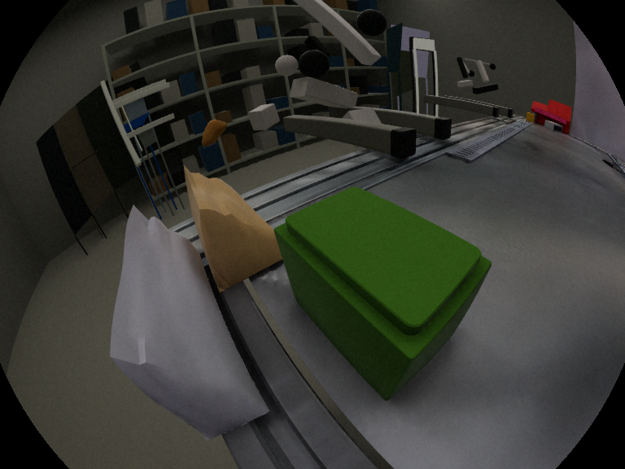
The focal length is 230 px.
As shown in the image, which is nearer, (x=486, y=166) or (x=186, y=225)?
(x=186, y=225)

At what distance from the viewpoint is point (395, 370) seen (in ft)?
0.171

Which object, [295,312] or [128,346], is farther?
[295,312]

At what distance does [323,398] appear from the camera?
669 millimetres

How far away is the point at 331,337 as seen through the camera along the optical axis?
93 millimetres

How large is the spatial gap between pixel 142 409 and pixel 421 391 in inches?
45.97

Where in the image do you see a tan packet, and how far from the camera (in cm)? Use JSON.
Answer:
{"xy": [220, 208], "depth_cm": 13.2}

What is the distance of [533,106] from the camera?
513mm

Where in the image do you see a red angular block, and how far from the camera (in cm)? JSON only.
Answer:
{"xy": [539, 109], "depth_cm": 49.0}

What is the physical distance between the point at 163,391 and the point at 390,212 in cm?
9.6

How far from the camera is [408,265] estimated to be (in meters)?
0.060

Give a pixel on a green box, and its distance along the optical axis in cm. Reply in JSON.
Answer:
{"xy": [381, 326], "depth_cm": 5.2}

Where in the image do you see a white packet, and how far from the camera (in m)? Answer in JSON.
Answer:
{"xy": [197, 374], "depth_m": 0.059}

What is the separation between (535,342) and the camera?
69 mm

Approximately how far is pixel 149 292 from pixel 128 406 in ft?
3.918

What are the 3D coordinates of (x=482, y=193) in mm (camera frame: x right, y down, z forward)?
(164, -40, 180)

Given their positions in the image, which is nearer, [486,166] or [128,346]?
[128,346]

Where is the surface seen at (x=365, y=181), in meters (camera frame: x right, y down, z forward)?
(0.053, -0.053, 0.224)

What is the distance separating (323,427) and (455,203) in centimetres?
18.8

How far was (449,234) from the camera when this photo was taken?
0.067 meters

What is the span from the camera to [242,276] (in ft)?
0.436
